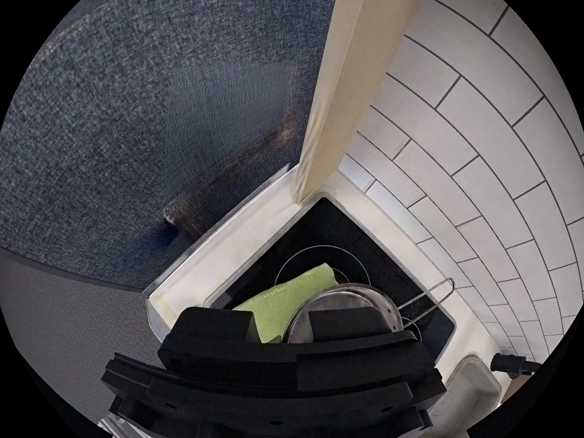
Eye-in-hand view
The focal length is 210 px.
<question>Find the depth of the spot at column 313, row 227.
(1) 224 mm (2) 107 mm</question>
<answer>(1) 224 mm</answer>
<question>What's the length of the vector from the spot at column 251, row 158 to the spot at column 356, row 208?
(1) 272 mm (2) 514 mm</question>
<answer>(1) 272 mm</answer>
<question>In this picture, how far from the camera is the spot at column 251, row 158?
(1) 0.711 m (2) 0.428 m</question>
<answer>(2) 0.428 m</answer>
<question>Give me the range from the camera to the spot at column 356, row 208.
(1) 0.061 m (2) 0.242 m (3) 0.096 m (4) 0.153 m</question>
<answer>(2) 0.242 m</answer>
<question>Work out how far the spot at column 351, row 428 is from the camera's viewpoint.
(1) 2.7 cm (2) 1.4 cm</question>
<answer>(1) 2.7 cm</answer>
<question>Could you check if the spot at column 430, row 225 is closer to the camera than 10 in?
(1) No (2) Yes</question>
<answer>(2) Yes</answer>
